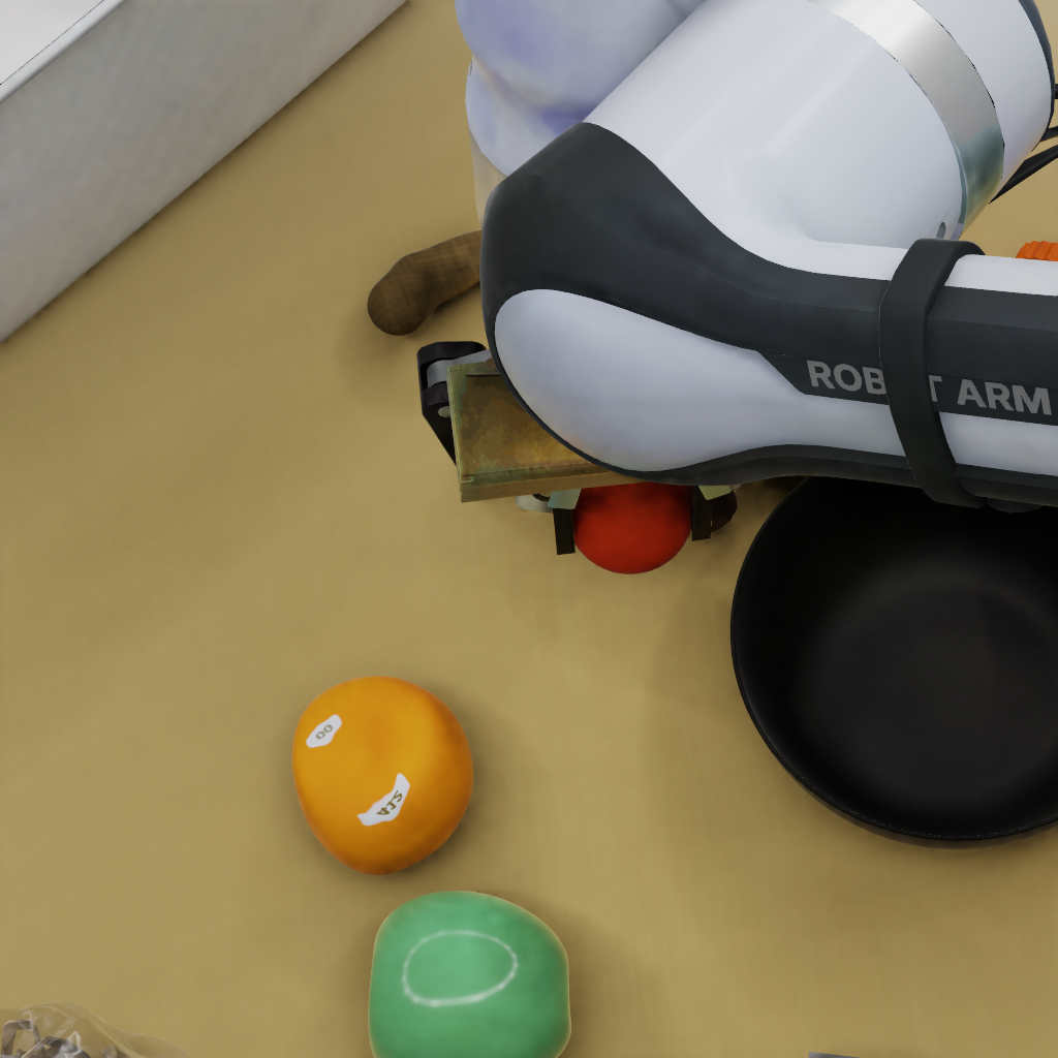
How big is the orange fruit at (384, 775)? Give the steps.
Real size: about 7.5 cm
Edge pixels: (339, 684), (425, 857)
Size in pixels = sqrt((425 - 339)^2 + (857 - 684)^2) = 193 px
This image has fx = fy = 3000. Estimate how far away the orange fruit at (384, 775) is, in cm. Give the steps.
Depth = focal length * real size / size in pixels = 3000 * 7.5 / 193 = 116.6 cm
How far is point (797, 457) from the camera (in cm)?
75.5
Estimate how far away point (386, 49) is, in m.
1.35
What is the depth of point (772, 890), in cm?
117.2
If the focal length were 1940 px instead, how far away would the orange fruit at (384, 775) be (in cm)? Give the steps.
Depth = focal length * real size / size in pixels = 1940 * 7.5 / 193 = 75.4 cm
